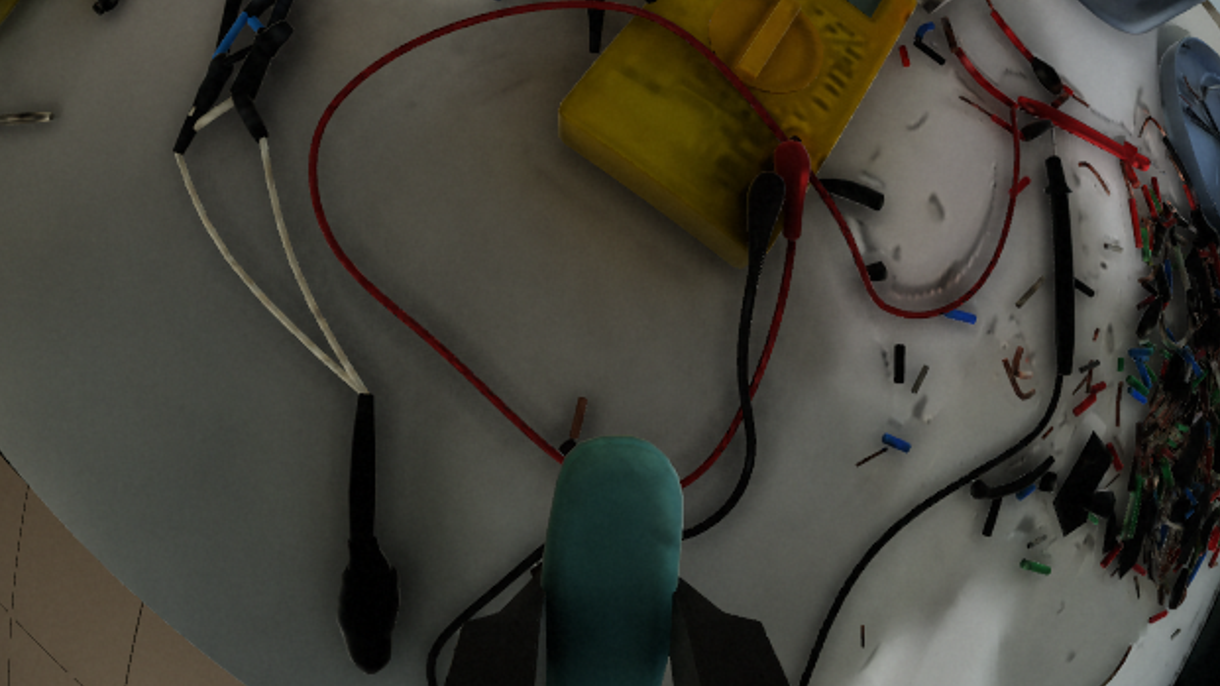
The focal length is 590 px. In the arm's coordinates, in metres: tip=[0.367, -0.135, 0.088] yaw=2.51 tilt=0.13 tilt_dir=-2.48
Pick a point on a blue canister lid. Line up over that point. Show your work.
Blue canister lid: at (1213, 173)
Where the gripper would land: (594, 514)
Error right in the image ≈ 0.369 m
Error up in the image ≈ 0.161 m
Image right, in the arm's axes = (cos(yaw), sin(yaw)) = (cos(2.51), sin(2.51)) = (-0.807, 0.590)
Image up, in the arm's axes = (-sin(yaw), cos(yaw)) = (-0.590, -0.807)
Move = error right * image right + error up * image up = 0.369 * (-0.807, 0.590) + 0.161 * (-0.590, -0.807) = (-0.393, 0.088) m
Goal = tip + move = (0.367, -0.135) + (-0.393, 0.088) = (-0.026, -0.047) m
Length of the move = sqrt((-0.393)^2 + 0.088^2) = 0.403 m
Lined up before the move (within 0.02 m)? 0.403 >= 0.02, so no
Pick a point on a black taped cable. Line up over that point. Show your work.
Black taped cable: at (368, 569)
Where the gripper would land: (594, 514)
Error right in the image ≈ -0.070 m
Error up in the image ≈ -0.016 m
Image right, in the arm's axes = (cos(yaw), sin(yaw)) = (cos(2.51), sin(2.51)) = (-0.807, 0.590)
Image up, in the arm's axes = (-sin(yaw), cos(yaw)) = (-0.590, -0.807)
Move = error right * image right + error up * image up = -0.070 * (-0.807, 0.590) + (-0.016) * (-0.590, -0.807) = (0.066, -0.028) m
Goal = tip + move = (0.367, -0.135) + (0.066, -0.028) = (0.433, -0.163) m
Length of the move = sqrt(0.066^2 + (-0.028)^2) = 0.072 m
Lined up before the move (within 0.02 m)? 0.072 >= 0.02, so no
